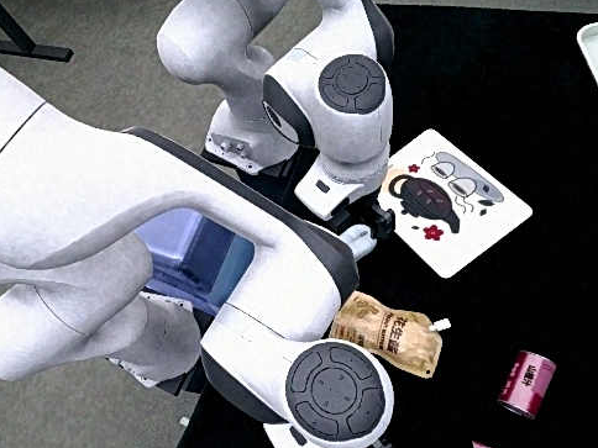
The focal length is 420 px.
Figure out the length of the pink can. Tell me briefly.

Looks like 9.5 cm.

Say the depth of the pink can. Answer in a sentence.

The depth is 64.2 cm.

